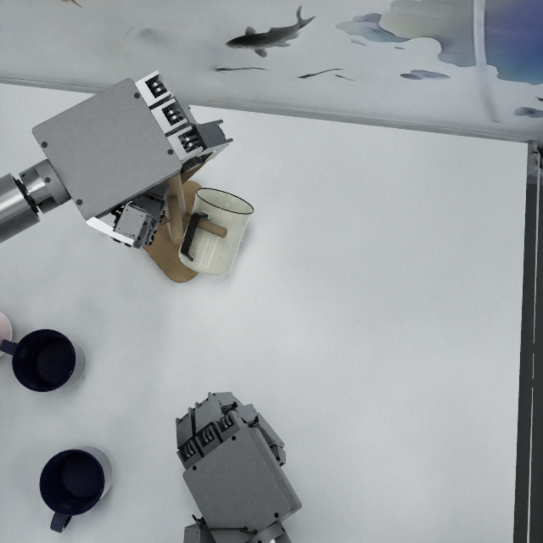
In this image, the depth of the spot at (304,357) is roughly 1009 mm.
The picture puts the spot at (235,377) at a depth of 996 mm.
The distance from the camera to the cream mug at pixel (230,207) comes out to 963 mm.
The picture puts the dark blue mug at pixel (87,481) at a depth of 949 mm.
Looking through the camera, the spot at (70,163) is about 613 mm away.
